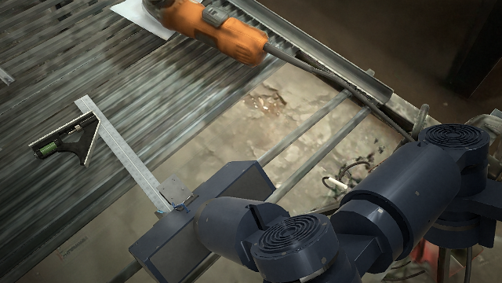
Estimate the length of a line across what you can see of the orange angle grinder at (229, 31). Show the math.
True span ≈ 6.6 cm
Endpoints: (220, 51), (235, 18)
Span in the image = √((235 - 220)² + (51 - 18)²) = 36 px
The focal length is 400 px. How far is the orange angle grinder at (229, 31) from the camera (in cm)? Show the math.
Distance from the camera = focal length × true span / span in the image = 400 × 6.6 / 36 = 73.3 cm
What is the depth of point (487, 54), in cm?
165.9
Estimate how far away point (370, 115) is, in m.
1.796
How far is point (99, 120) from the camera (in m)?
0.651
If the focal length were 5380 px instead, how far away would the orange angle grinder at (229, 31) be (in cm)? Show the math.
Distance from the camera = focal length × true span / span in the image = 5380 × 6.6 / 36 = 986.3 cm
